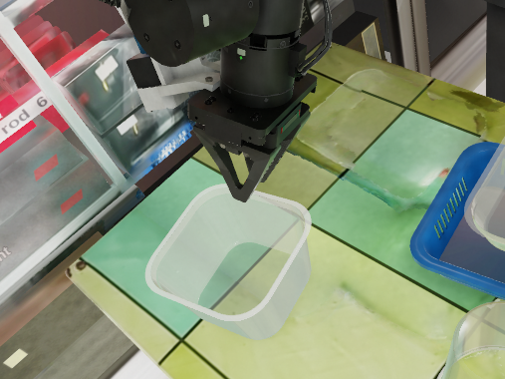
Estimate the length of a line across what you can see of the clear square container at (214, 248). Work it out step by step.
True size ≈ 14.5 cm
Opposite edges: (177, 219), (302, 290)
Size in the image = √((302 - 177)² + (290 - 219)²) = 144 px
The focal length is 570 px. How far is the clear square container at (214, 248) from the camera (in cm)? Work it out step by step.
Distance from the camera = focal length × true size / size in the image = 570 × 14.5 / 144 = 57.4 cm
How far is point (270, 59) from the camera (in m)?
0.402
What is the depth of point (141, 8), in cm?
33.3
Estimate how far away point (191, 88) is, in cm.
44.6
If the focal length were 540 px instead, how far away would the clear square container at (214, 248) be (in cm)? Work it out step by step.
Distance from the camera = focal length × true size / size in the image = 540 × 14.5 / 144 = 54.4 cm
